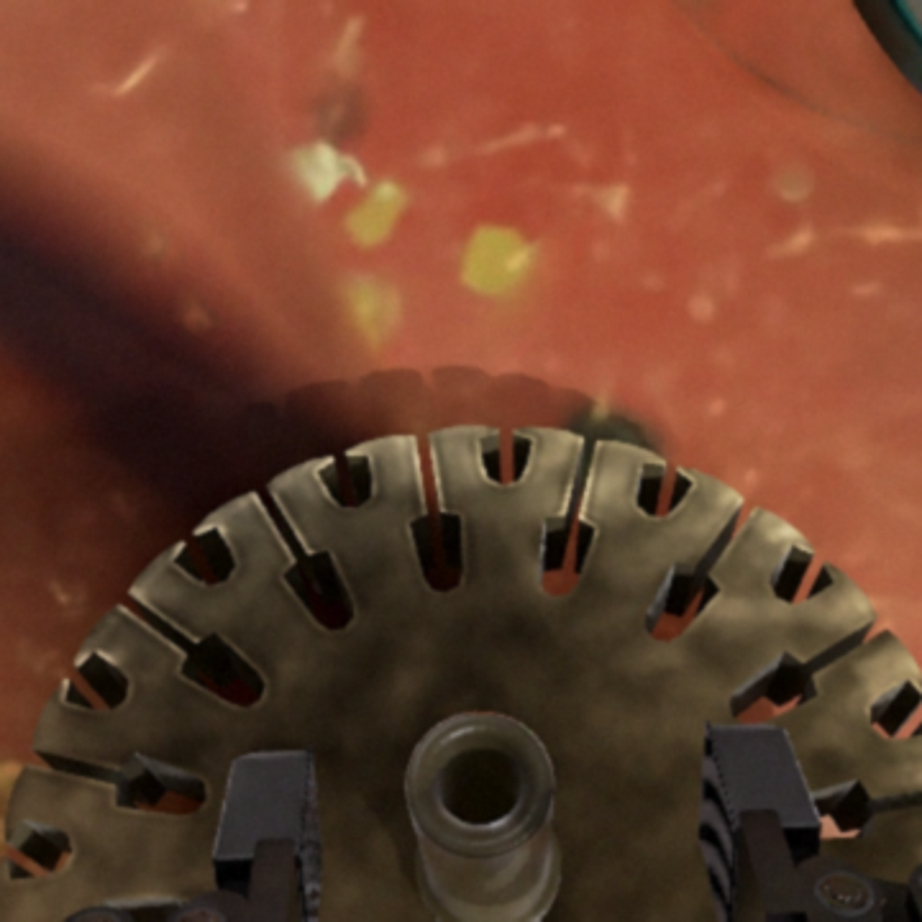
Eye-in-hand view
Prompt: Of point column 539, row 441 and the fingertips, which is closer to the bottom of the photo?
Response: the fingertips

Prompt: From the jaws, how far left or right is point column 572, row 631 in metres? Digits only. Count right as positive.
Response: +0.011

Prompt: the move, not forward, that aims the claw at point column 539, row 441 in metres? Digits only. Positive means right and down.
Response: +0.008, -0.010

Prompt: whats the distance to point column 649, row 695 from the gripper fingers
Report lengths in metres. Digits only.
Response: 0.042

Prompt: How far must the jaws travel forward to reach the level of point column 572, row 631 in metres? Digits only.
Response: 0.042

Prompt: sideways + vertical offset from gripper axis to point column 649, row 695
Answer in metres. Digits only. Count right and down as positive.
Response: +0.021, +0.013

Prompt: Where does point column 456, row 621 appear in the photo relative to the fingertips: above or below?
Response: above

